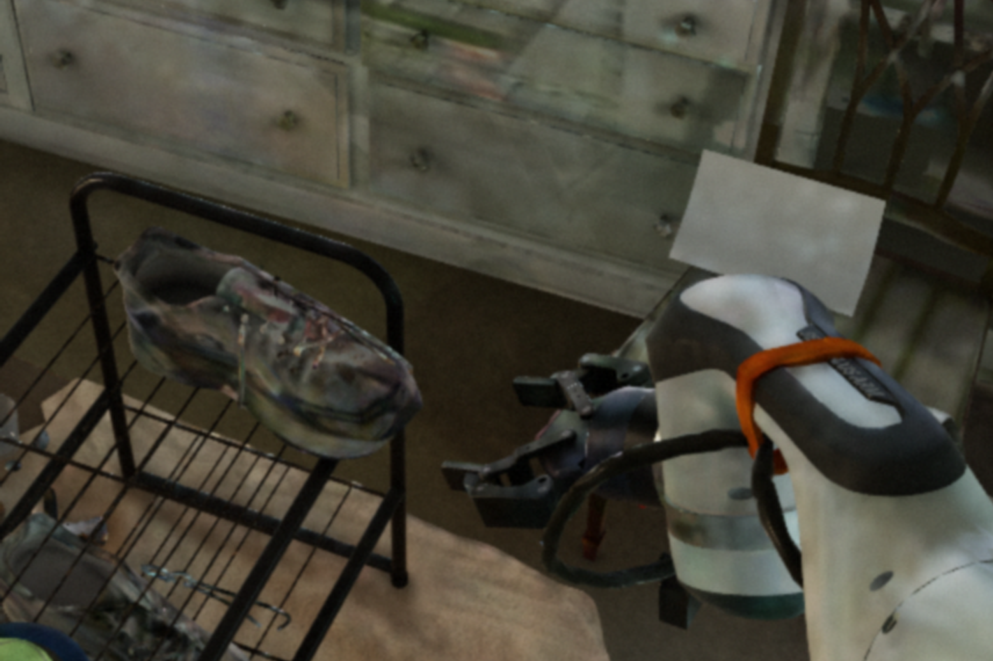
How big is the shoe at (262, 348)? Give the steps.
Physical size ≈ 24.9 cm
Edge pixels: (112, 267), (403, 425)
Size in the image = √((403 − 112)² + (425 − 267)²) = 331 px
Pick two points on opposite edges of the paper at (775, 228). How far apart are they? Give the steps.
Physical size ≈ 28.6 cm
Edge pixels: (688, 200), (871, 259)
Size in the image = √((871 − 688)² + (259 − 200)²) = 192 px
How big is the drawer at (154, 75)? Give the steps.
Physical size ≈ 63.7 cm
Edge pixels: (21, 41), (349, 126)
Size in the image = √((349 − 21)² + (126 − 41)²) = 339 px
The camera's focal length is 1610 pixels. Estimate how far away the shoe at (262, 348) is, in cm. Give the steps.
Depth = focal length × physical size ÷ size in the image = 1610 × 24.9 ÷ 331 = 121.1 cm
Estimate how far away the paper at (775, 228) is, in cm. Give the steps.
Depth = focal length × physical size ÷ size in the image = 1610 × 28.6 ÷ 192 = 239.8 cm
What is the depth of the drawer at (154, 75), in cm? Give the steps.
Depth = focal length × physical size ÷ size in the image = 1610 × 63.7 ÷ 339 = 302.5 cm
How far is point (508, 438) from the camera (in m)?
2.687
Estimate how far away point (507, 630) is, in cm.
150.1
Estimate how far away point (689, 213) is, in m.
2.407
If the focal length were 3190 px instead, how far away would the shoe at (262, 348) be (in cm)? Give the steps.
Depth = focal length × physical size ÷ size in the image = 3190 × 24.9 ÷ 331 = 240.0 cm
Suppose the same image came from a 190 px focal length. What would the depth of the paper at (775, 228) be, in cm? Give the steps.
Depth = focal length × physical size ÷ size in the image = 190 × 28.6 ÷ 192 = 28.3 cm
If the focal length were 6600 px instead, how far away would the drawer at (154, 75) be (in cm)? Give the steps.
Depth = focal length × physical size ÷ size in the image = 6600 × 63.7 ÷ 339 = 1240.2 cm
